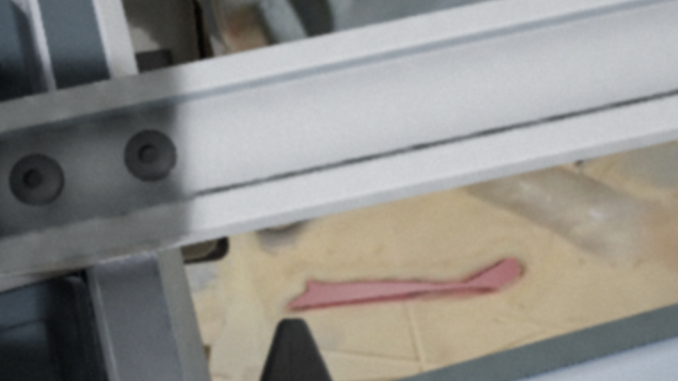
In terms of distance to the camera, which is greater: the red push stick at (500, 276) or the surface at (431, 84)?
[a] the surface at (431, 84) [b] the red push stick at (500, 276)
b
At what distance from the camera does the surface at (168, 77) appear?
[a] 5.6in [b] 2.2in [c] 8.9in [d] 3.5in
d
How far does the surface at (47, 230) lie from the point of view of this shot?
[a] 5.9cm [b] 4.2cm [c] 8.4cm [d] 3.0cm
c
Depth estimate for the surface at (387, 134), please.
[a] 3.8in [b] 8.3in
a
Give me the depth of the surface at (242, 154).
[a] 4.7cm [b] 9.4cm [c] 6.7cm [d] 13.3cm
b
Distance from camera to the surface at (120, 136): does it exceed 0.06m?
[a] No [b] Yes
b
